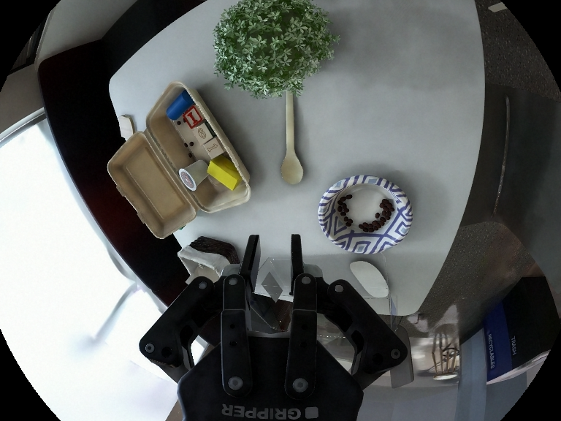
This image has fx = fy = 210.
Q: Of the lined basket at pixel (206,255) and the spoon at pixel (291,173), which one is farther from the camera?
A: lined basket
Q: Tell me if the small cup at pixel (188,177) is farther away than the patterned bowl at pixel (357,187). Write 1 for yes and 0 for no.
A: 1
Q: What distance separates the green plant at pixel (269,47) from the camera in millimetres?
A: 143
